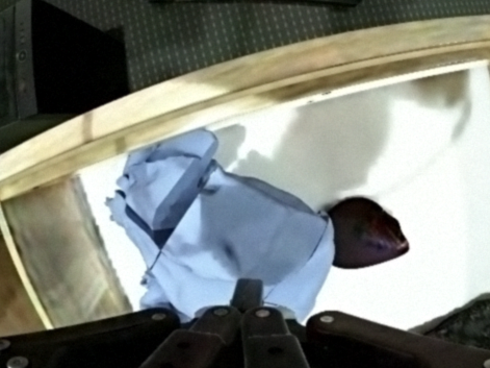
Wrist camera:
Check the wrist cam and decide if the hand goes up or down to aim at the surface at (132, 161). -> up
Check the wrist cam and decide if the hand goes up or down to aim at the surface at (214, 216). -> up
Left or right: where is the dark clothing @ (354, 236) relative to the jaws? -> right
